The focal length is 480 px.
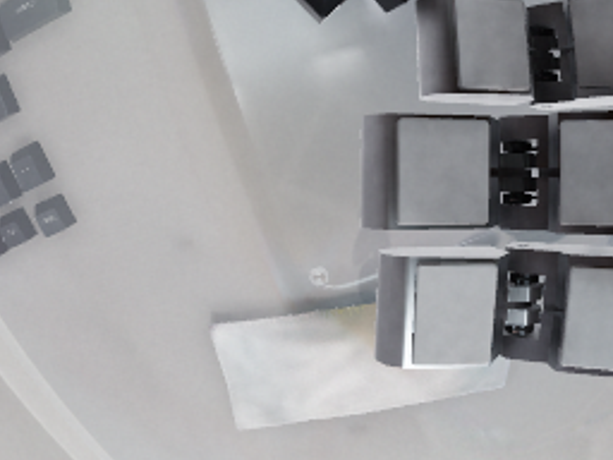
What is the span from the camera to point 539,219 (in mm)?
115

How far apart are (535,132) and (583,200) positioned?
23 millimetres

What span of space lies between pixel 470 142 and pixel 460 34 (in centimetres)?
3.0

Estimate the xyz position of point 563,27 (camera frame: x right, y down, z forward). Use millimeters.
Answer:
(74, -58, 115)

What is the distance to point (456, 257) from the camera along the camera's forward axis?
4.34 inches

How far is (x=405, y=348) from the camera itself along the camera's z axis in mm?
114

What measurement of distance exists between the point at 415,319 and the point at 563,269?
4.0 centimetres

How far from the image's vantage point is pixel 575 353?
0.334 ft

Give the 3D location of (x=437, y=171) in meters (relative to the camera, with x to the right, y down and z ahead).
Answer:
(0.031, -0.014, 0.110)

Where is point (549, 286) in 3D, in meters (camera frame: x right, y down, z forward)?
(0.063, 0.016, 0.112)

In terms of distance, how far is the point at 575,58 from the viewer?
0.108 metres

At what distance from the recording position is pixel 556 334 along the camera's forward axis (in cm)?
10.8

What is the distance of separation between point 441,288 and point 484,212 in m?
0.022

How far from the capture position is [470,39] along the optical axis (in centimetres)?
11.2

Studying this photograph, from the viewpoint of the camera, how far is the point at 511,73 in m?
0.113

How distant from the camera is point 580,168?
101 mm
